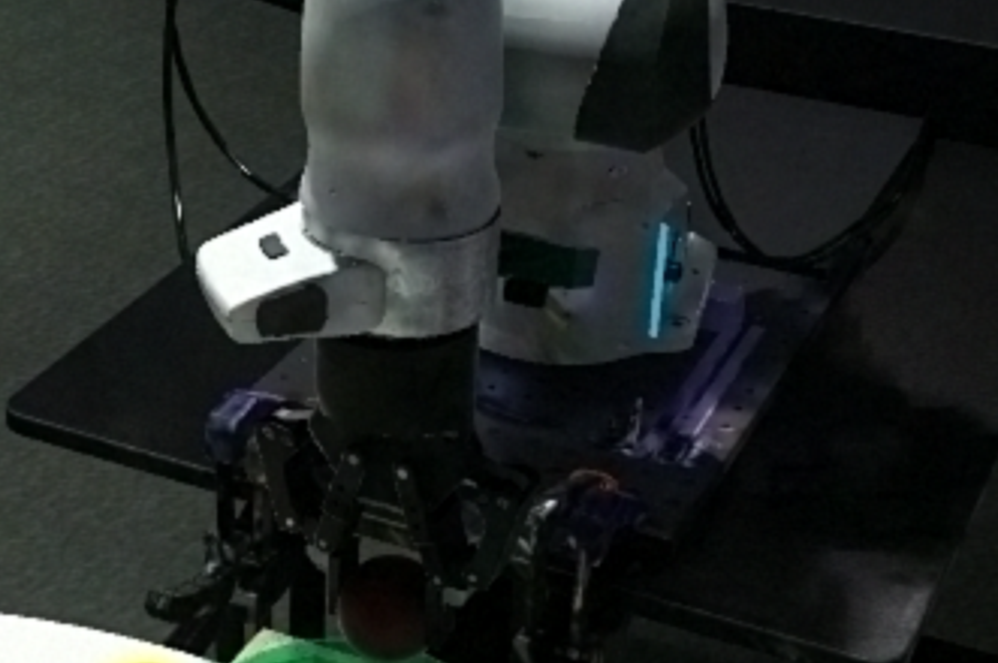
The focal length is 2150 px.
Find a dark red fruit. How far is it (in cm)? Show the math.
Position in the image: (369, 628)
Edges: (382, 554), (382, 662)
Apparent size = 662 − 554 = 108 px
Physical size ≈ 5.1 cm
Distance from the camera = focal length × physical size ÷ apparent size = 2150 × 5.1 ÷ 108 = 101.5 cm
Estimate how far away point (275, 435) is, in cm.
101.9
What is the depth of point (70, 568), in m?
2.597
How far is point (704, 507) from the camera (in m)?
1.321
